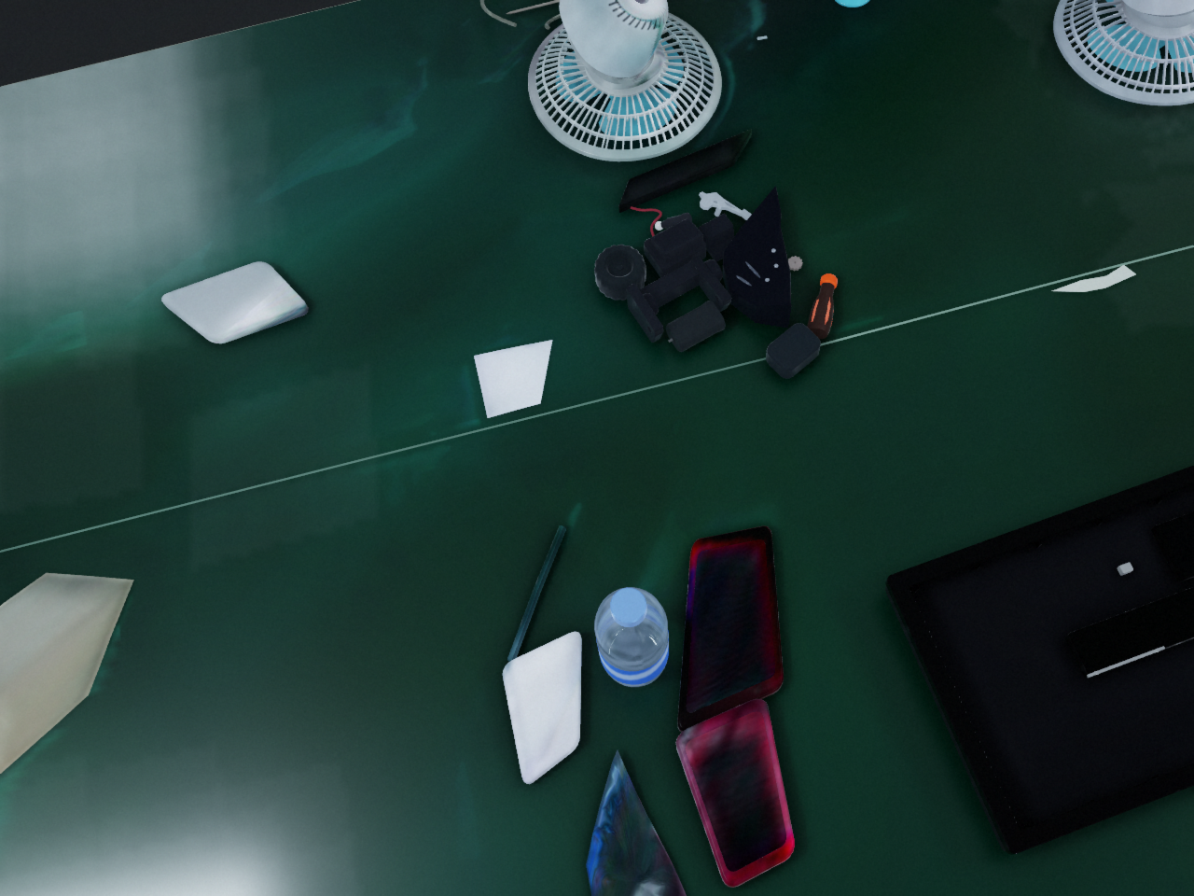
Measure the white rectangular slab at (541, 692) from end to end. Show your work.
Actual size: about 12.7 cm
Opposite edges: (540, 776), (542, 645)
Apparent size = sqrt((542 - 540)^2 + (776 - 645)^2) = 131 px
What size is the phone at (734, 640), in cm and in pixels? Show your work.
Actual size: about 18.4 cm
Opposite edges: (729, 709), (743, 530)
Apparent size = sqrt((743 - 729)^2 + (709 - 530)^2) = 180 px
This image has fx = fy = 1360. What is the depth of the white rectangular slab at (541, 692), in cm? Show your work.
Distance = focal length * actual size / apparent size = 1360 * 12.7 / 131 = 131.8 cm
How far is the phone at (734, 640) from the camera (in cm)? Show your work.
Distance = focal length * actual size / apparent size = 1360 * 18.4 / 180 = 139.0 cm
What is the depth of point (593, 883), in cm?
128.3
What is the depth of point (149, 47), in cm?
262.9
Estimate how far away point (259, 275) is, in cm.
154.0
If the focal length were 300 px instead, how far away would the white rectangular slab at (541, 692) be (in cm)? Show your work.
Distance = focal length * actual size / apparent size = 300 * 12.7 / 131 = 29.1 cm
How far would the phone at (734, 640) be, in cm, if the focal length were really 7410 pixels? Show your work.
Distance = focal length * actual size / apparent size = 7410 * 18.4 / 180 = 757.5 cm
